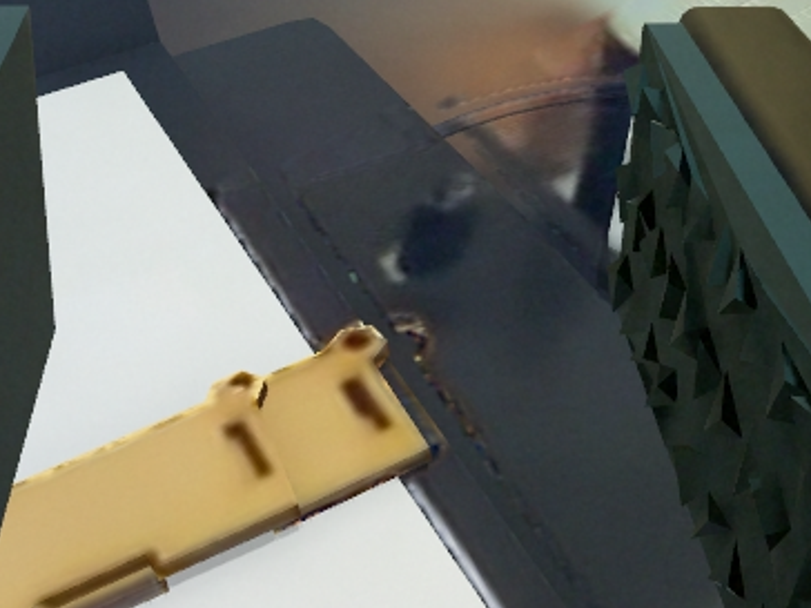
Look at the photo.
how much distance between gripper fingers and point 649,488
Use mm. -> I estimate 147 mm.
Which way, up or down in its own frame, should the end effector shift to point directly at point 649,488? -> It's down.
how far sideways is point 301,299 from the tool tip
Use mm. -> I'd say 2 mm left.
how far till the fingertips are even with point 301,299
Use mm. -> It's 139 mm.
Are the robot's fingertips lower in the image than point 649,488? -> No.
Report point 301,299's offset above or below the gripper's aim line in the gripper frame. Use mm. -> Point 301,299 is 80 mm down.
